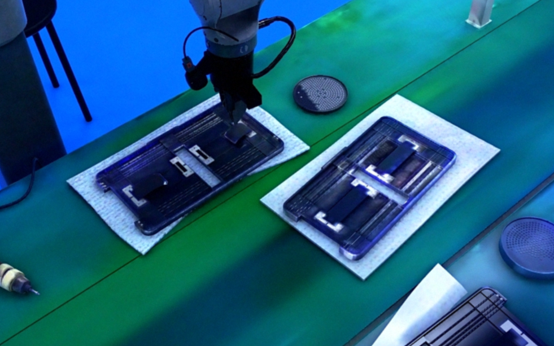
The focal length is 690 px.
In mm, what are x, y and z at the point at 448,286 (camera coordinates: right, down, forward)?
(244, 162, 980)

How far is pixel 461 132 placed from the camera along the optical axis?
1187 millimetres

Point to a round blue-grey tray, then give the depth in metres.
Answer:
(524, 246), 1.009 metres

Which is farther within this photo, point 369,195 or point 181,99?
point 181,99

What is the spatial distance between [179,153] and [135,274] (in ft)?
0.791

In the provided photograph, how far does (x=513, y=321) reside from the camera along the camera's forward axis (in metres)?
0.932

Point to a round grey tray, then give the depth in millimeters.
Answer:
(321, 92), 1257 millimeters

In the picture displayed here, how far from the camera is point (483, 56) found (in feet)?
4.368

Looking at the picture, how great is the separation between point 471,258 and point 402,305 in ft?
0.448

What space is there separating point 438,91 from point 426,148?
16.4 centimetres

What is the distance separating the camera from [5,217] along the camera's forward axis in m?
1.083

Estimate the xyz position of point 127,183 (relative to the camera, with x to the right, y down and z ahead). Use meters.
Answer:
(-0.242, 0.017, 1.111)

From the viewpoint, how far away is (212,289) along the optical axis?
990mm

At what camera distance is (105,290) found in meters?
0.992

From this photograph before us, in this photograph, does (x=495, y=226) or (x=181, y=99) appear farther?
(x=181, y=99)

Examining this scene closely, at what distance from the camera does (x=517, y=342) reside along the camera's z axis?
91.0cm

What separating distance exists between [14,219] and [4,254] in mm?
68

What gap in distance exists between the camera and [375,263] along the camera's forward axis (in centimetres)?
100.9

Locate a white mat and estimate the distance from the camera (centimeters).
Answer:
(397,107), 123.2 centimeters

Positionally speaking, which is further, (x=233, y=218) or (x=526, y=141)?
(x=526, y=141)
